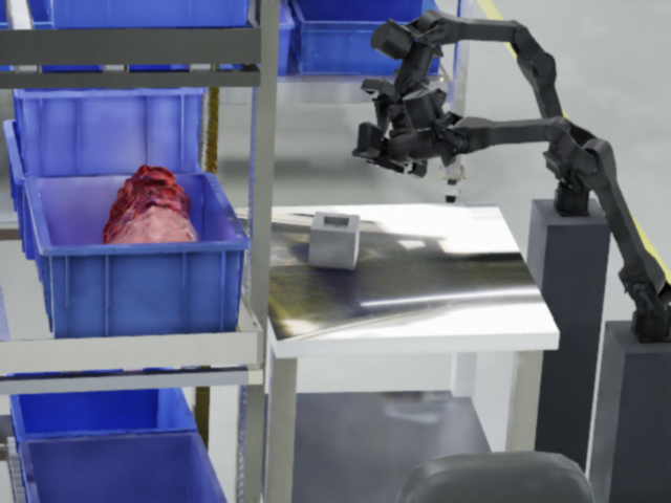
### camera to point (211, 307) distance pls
about 3.93 meters

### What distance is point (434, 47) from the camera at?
about 4.56 meters

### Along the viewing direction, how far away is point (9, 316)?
about 5.98 meters

